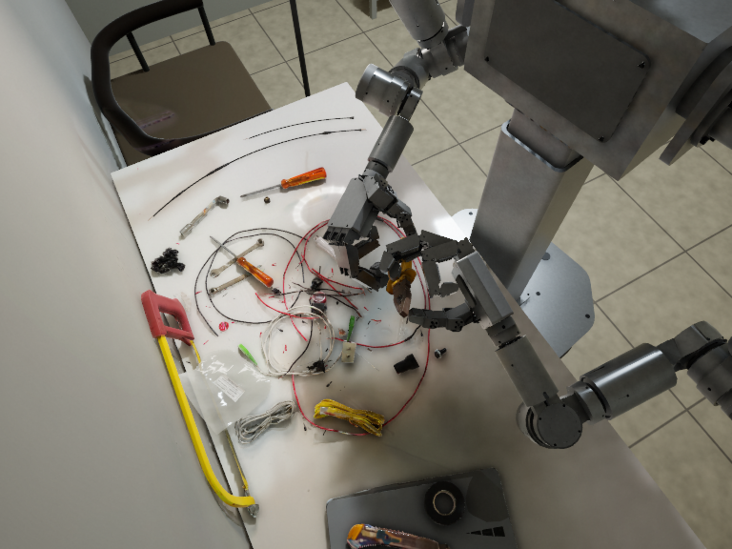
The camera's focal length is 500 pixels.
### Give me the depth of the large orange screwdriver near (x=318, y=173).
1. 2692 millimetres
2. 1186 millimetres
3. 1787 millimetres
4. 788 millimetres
2. 1186 millimetres

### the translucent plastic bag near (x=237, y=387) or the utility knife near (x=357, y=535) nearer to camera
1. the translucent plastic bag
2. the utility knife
2. the utility knife

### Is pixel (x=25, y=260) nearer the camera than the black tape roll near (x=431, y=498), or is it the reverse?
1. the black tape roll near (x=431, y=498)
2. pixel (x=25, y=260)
2. pixel (x=25, y=260)

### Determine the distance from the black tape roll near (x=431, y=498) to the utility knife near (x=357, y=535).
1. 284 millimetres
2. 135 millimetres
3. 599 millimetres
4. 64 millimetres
2. 135 millimetres

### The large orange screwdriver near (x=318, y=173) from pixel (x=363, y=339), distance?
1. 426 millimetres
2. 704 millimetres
1. 426 millimetres

